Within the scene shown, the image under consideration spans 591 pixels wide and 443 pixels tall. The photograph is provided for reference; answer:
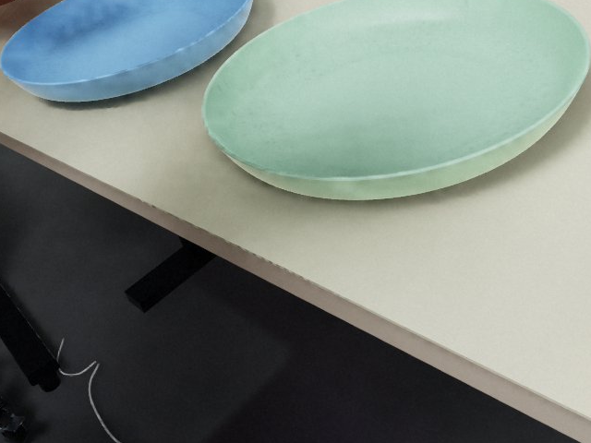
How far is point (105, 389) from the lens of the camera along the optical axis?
132.0 centimetres

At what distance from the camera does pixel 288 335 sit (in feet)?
4.35

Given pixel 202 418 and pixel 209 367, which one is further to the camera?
pixel 209 367

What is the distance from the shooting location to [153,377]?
131.6cm

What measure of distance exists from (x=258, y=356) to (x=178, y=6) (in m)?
0.86

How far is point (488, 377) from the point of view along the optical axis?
25.3 cm

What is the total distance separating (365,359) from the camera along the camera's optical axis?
1.25 meters

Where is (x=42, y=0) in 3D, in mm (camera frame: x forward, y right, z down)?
(668, -248, -217)

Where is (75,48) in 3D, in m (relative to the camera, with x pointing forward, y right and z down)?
(0.536, -0.173, -0.136)

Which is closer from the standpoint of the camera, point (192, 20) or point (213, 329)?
point (192, 20)

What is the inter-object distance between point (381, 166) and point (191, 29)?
246mm

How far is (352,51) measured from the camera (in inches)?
16.72

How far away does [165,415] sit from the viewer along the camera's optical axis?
1.24m

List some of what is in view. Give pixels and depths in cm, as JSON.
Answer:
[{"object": "blue plate", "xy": [100, 55], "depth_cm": 51.3}, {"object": "green plate", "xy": [404, 68], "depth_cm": 39.7}]

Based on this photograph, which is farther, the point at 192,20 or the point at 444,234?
the point at 192,20

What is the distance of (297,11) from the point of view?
50.6cm

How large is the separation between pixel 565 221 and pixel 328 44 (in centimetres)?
20.2

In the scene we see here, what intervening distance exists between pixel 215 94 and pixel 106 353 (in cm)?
111.3
